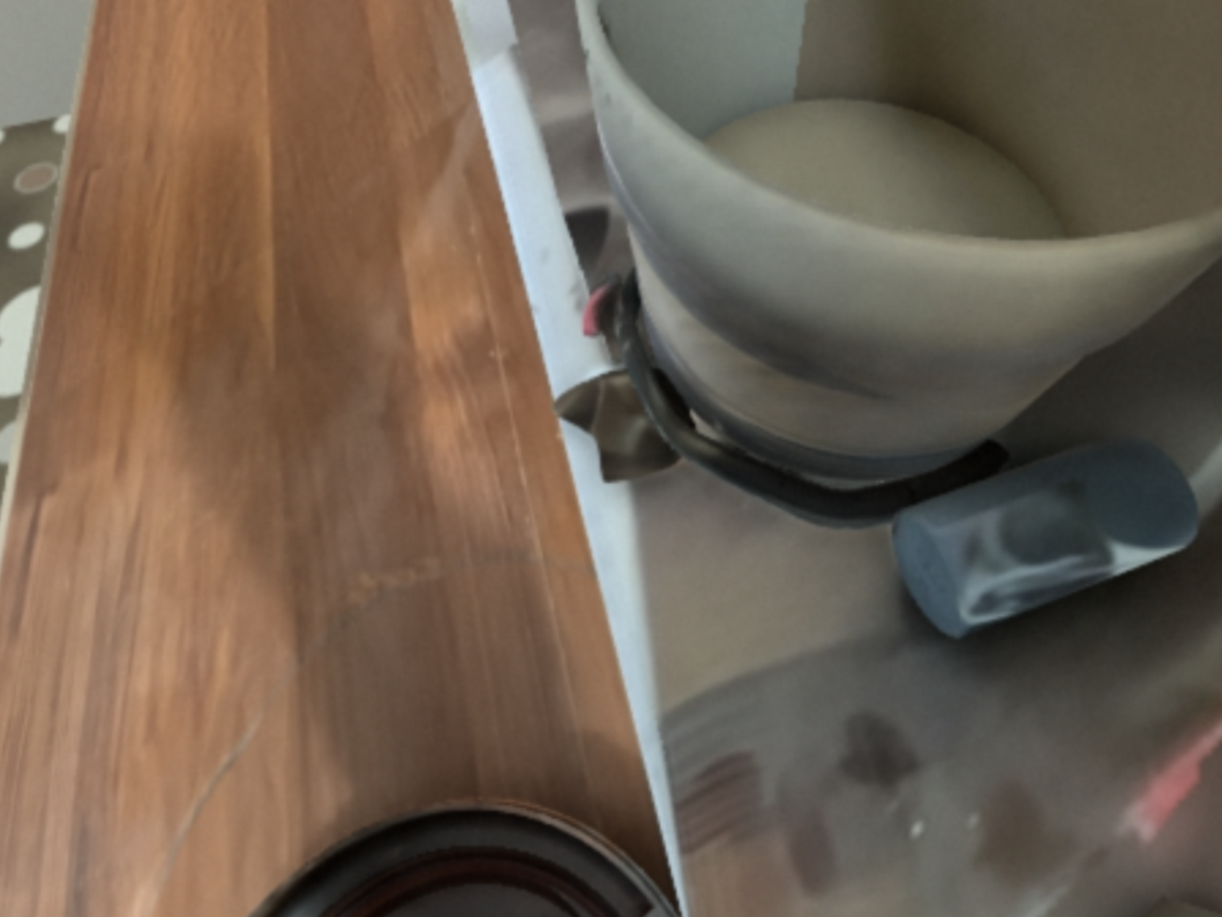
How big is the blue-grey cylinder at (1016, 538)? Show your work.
Real size ~ 7.7 cm
Edge pixels: (906, 583), (1183, 472)
Apparent size = sqrt((1183 - 906)**2 + (583 - 472)**2) = 298 px
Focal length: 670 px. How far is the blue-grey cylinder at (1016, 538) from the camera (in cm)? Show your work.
Depth = focal length * real size / apparent size = 670 * 7.7 / 298 = 17.3 cm
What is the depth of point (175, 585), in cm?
42.2
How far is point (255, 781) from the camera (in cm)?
37.1
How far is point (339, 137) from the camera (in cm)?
61.4
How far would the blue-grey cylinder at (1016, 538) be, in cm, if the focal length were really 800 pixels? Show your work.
Depth = focal length * real size / apparent size = 800 * 7.7 / 298 = 20.7 cm
